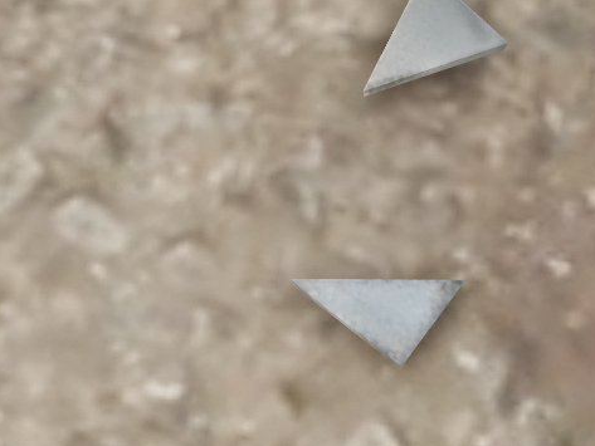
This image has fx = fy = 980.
Operator: I want to know how far the steel triangle offcut located at (403, 309) is from the camera. Tell me briefly.
Robot: That's 15.1 centimetres.
Operator: distance from camera to the point at (453, 295)? Tell me briefly.
Robot: The depth is 15.1 centimetres.
Operator: What's the length of the vector from the point at (496, 33) to the steel triangle offcut located at (403, 309)? Tell me briefly.
Robot: About 4.8 centimetres apart.
